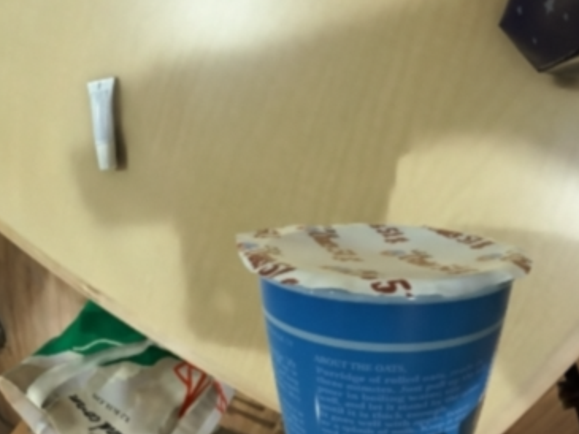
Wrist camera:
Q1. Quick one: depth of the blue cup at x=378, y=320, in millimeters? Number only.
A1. 98

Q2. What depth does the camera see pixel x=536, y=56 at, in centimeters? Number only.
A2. 16.3

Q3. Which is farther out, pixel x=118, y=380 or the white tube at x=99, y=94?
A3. pixel x=118, y=380

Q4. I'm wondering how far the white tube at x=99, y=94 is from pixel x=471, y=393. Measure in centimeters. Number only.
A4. 30.6

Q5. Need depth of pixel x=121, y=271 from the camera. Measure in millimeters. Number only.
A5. 356

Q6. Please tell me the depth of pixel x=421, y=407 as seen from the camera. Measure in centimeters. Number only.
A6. 10.2

